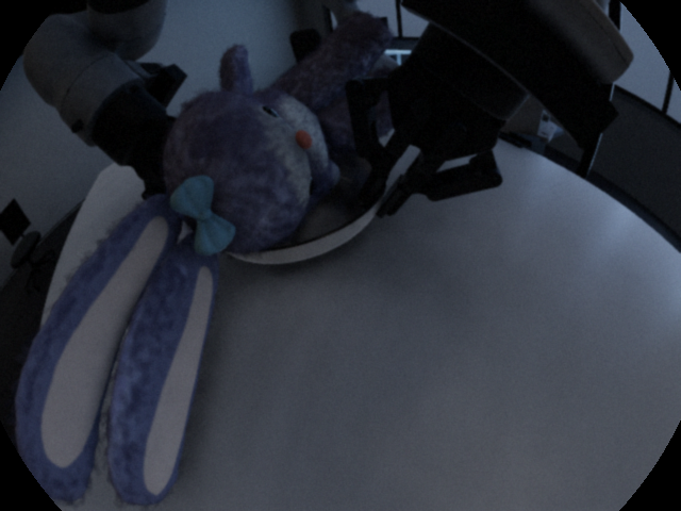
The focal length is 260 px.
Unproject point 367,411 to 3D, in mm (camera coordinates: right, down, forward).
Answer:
(16, 89, 131)

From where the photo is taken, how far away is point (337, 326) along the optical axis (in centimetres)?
17.2

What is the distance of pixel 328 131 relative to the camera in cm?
23.2

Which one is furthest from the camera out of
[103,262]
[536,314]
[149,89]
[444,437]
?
[149,89]

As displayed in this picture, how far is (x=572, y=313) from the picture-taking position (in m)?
0.144

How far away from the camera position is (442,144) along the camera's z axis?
148 mm

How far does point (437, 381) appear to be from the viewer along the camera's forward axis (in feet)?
0.448

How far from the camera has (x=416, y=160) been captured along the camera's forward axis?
0.615 feet

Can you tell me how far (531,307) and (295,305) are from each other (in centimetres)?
18.0

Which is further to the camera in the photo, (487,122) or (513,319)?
(513,319)

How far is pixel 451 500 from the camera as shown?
0.280 ft

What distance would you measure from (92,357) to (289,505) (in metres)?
0.124

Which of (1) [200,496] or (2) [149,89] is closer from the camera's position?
(1) [200,496]

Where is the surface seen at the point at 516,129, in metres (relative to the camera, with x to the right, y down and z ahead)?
(0.297, -0.213, 0.334)

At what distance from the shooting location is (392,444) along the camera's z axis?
0.378ft

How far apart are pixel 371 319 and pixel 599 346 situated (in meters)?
0.186

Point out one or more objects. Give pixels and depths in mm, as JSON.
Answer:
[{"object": "purple rabbit doll", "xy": [217, 192], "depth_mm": 117}]
